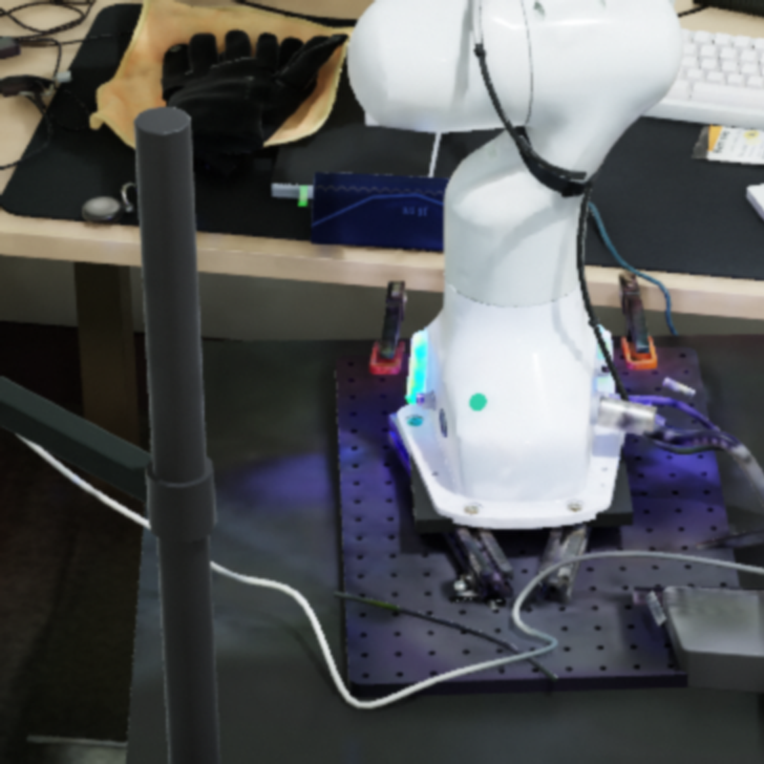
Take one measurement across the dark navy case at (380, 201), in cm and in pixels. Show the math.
Physical size ≈ 6.4 cm
Edge pixels: (378, 248), (382, 174)
Size in the image = √((382 − 378)² + (248 − 174)²) = 74 px
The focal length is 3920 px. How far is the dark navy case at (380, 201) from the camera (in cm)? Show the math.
Depth = focal length × physical size ÷ size in the image = 3920 × 6.4 ÷ 74 = 339.0 cm
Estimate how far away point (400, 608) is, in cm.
299.7
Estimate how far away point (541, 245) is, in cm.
302.6
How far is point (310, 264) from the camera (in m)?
3.411
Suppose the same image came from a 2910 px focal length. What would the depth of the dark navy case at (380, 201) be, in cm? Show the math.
Depth = focal length × physical size ÷ size in the image = 2910 × 6.4 ÷ 74 = 251.7 cm
